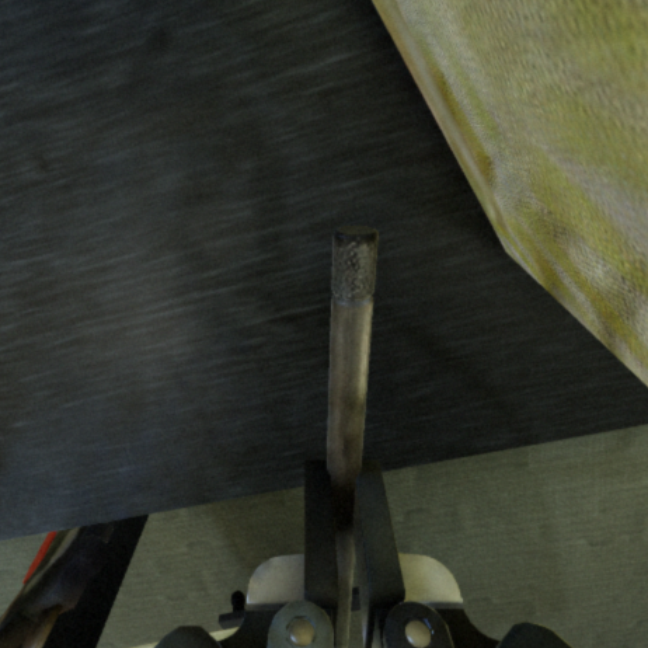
At what distance from the camera does the spot at (522, 535) appear?
1. 417.6 cm
2. 132.2 cm
3. 234.9 cm
4. 742.3 cm
2.
Determine the distance from the spot at (306, 439) to the spot at (139, 579).
1. 158.4 cm
2. 300.7 cm
1.
Can you measure the spot at (500, 303) to the spot at (522, 535)?
1. 232.5 cm
2. 142.1 cm
3. 86.9 cm
2.
Estimate depth: the spot at (306, 439).
1. 17.9 cm
2. 25.3 cm
3. 12.7 cm
4. 35.8 cm
1.
From the camera, how far is the spot at (103, 212)?
1. 13.3 cm
2. 91.9 cm
3. 25.4 cm
4. 48.3 cm
1.
